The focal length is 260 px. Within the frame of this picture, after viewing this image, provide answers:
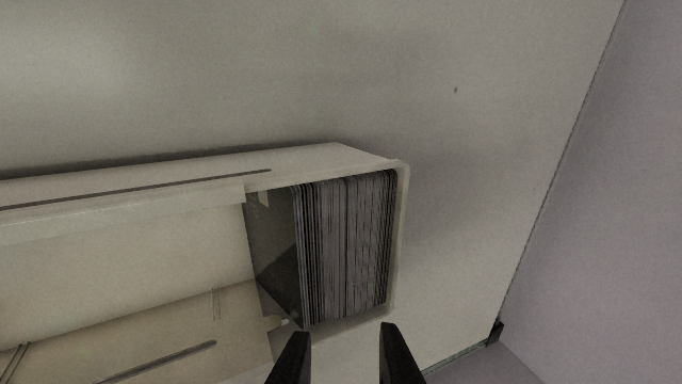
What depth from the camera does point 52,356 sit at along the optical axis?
0.13 metres

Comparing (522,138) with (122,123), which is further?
(522,138)

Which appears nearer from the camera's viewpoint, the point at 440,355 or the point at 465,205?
the point at 465,205

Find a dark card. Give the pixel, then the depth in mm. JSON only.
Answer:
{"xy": [275, 251], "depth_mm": 138}

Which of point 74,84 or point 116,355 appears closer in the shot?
point 74,84

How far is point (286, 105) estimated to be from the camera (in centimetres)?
14.5

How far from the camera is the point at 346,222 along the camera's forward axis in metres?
0.12

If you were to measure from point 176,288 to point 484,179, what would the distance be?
0.834 ft

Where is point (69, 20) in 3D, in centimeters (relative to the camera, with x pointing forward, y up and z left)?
(10.0, 6.4, 10.2)

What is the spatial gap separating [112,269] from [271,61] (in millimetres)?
134

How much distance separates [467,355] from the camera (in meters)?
0.40

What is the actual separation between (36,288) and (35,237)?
0.296 ft

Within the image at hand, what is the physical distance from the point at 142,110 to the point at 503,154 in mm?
267

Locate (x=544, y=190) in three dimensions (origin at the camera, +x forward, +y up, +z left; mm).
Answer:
(297, 2, -228)

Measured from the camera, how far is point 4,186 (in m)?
0.10

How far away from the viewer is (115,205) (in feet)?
0.25

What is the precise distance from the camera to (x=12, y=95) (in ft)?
0.33

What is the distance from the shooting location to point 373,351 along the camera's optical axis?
27.9 centimetres
